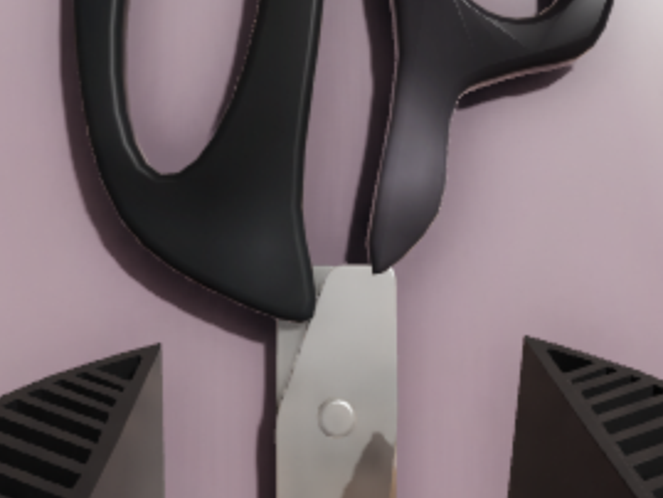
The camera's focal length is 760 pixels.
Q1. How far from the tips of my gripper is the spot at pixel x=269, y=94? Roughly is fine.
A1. About 5 cm.

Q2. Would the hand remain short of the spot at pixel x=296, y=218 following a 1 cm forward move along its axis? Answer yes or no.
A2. Yes.

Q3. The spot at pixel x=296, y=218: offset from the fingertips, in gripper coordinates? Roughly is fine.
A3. 1 cm left; 2 cm up; 3 cm forward.

